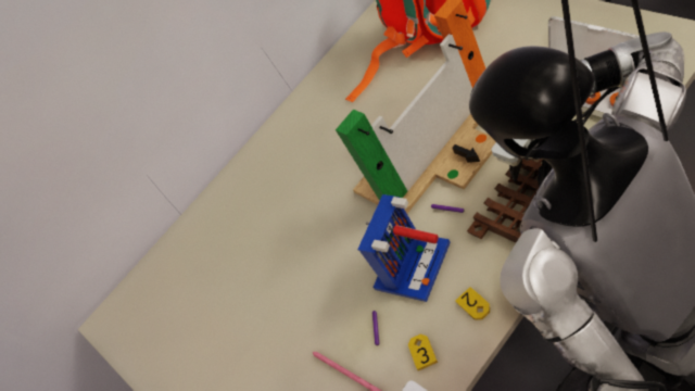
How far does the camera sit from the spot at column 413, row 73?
160 centimetres

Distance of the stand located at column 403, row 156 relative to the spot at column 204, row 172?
52 centimetres

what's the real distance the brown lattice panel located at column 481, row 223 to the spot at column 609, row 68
34 centimetres

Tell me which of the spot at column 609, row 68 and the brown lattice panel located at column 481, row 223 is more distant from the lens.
The brown lattice panel located at column 481, row 223

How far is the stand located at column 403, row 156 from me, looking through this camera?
134 centimetres

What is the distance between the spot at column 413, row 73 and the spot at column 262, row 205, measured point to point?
44 centimetres

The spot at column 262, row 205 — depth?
154 centimetres

